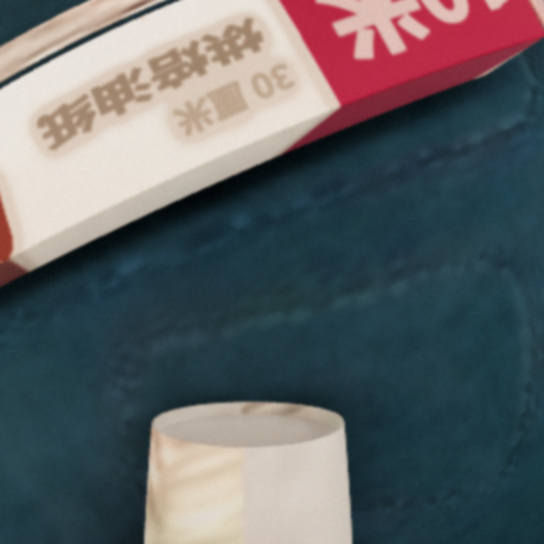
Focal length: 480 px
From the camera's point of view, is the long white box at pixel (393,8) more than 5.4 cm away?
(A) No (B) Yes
(B)
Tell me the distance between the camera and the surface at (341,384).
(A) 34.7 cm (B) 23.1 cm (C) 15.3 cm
(C)
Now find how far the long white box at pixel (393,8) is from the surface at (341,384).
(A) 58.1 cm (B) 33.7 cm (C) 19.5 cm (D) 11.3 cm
(D)
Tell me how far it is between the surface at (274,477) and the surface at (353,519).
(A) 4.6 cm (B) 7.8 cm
(B)
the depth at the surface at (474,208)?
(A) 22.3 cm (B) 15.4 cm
(B)
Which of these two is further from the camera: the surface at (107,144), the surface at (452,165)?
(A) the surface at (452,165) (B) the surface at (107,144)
(A)
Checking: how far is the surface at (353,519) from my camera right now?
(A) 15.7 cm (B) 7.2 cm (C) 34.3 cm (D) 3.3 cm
(A)
